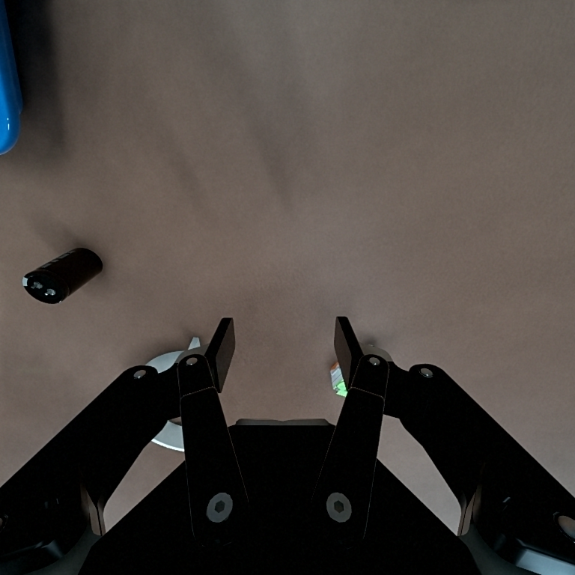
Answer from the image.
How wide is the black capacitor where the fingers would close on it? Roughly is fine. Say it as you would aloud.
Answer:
Three centimetres.
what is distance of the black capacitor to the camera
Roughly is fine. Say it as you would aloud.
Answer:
Eighteen centimetres.
